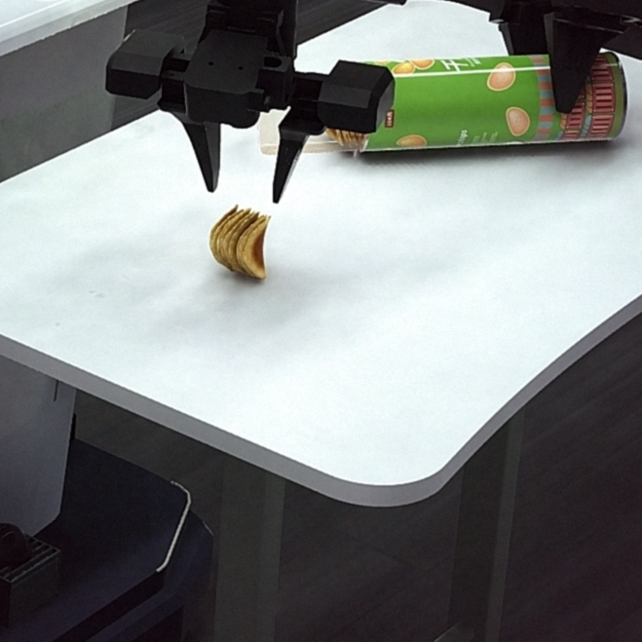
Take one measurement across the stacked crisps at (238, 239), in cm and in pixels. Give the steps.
Actual size ≈ 4.2 cm
Endpoints: (236, 270), (241, 209)
Apparent size = √((241 - 236)² + (270 - 209)²) = 61 px
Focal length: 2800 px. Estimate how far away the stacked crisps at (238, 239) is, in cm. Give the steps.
Depth = focal length × actual size / apparent size = 2800 × 4.2 / 61 = 192.8 cm
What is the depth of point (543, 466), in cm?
302.7
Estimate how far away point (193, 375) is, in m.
1.79
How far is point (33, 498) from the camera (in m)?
2.56
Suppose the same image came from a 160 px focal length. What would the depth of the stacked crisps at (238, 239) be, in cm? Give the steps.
Depth = focal length × actual size / apparent size = 160 × 4.2 / 61 = 11.0 cm
